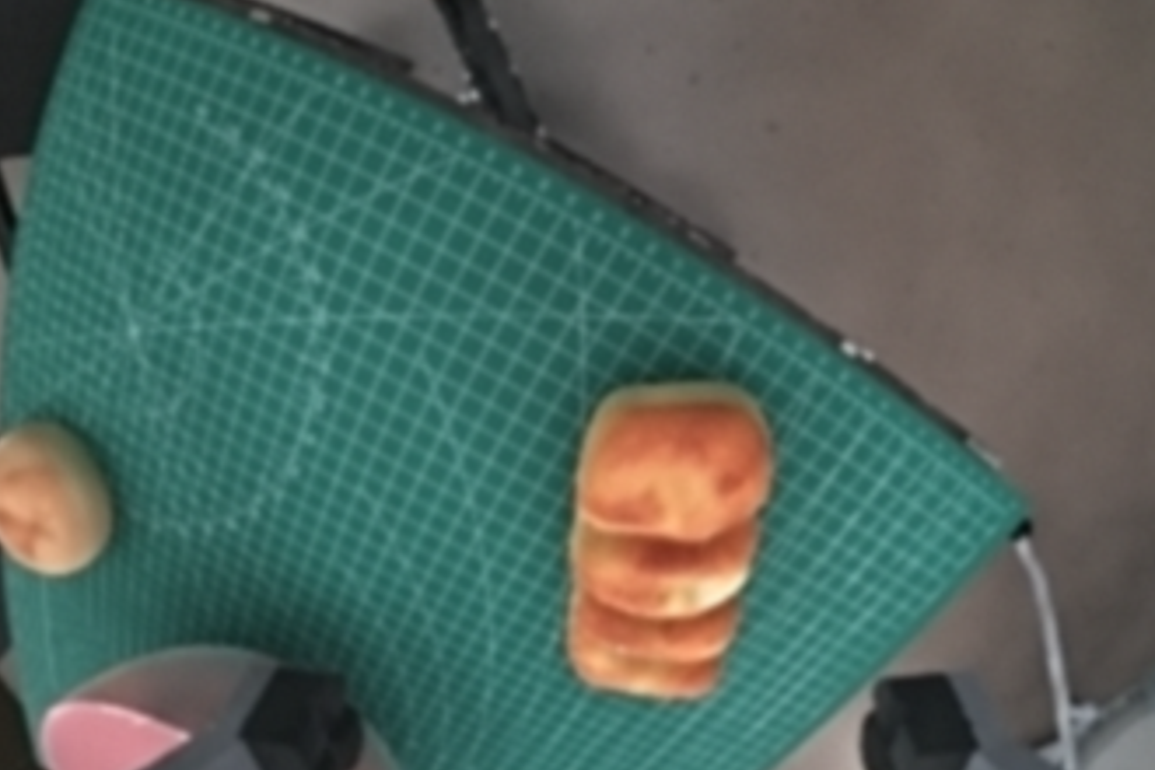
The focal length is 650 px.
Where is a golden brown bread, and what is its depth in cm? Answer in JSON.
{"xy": [698, 470], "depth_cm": 18.4}
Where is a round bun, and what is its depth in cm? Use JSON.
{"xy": [26, 505], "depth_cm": 19.4}
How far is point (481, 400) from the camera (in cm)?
22.2
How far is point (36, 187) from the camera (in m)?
0.174
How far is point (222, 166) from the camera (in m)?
0.181
